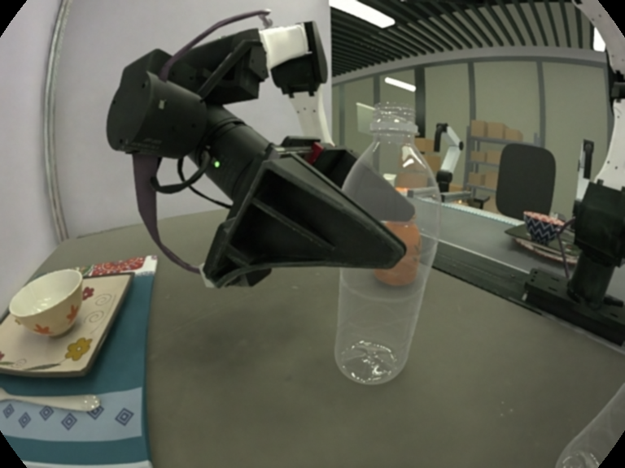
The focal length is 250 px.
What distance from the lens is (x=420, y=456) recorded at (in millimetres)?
114

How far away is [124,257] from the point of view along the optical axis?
0.415 metres

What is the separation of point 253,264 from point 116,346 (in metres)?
0.203

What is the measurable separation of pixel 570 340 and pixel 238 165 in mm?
405

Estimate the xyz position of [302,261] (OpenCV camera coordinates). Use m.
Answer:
(-0.006, 0.015, 0.139)

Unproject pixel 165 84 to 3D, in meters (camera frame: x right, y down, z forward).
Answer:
(-0.094, -0.096, 0.124)

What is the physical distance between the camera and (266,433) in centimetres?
13.9

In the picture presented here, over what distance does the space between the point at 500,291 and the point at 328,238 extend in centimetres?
32.0

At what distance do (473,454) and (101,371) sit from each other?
1.042 feet

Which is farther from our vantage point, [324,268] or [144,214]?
[324,268]

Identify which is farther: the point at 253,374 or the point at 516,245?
the point at 516,245

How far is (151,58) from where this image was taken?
112 millimetres

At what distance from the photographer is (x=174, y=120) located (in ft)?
0.449

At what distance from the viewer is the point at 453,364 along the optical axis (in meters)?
0.191

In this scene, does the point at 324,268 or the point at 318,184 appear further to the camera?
the point at 324,268

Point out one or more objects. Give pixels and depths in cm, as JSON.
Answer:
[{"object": "white bowl", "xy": [59, 297], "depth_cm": 20.6}]

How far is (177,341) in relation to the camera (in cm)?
22.3

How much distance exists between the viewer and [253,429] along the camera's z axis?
0.464 ft
